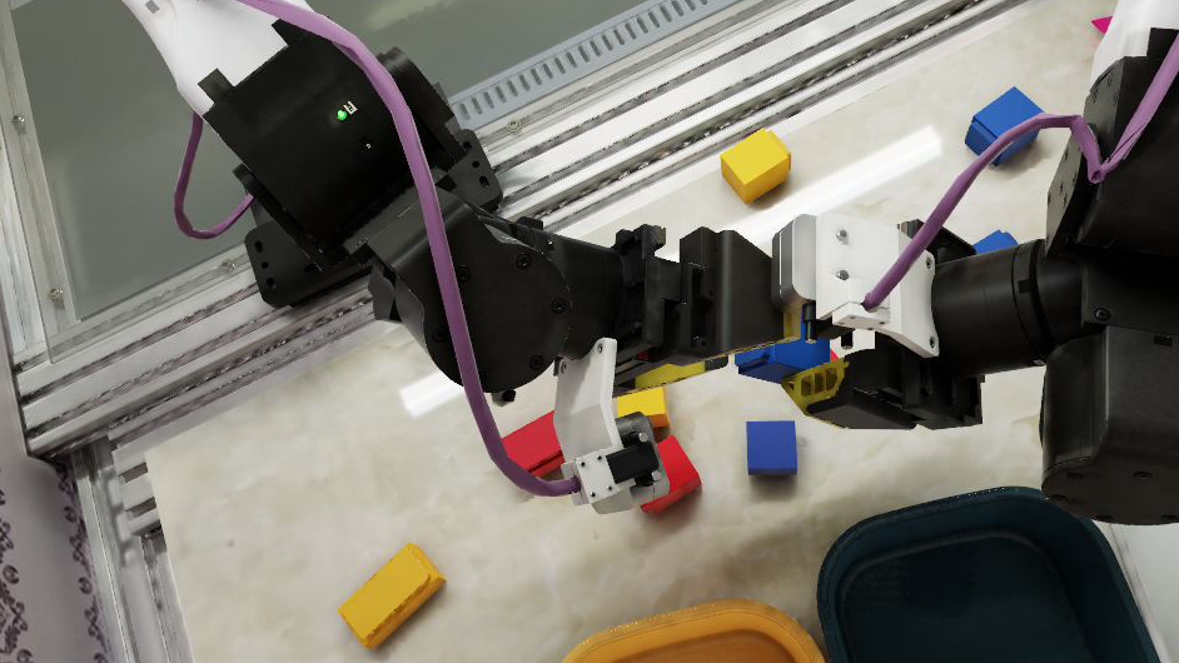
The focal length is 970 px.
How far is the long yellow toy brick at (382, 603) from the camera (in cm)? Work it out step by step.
Real size ~ 6.6 cm
Opposite edges: (353, 631), (430, 559)
Apparent size = sqrt((430 - 353)**2 + (631 - 559)**2) = 105 px
Depth = focal length * real size / apparent size = 970 * 6.6 / 105 = 61.0 cm
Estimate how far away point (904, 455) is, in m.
0.641
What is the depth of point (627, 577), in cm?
64.0
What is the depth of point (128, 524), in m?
0.765
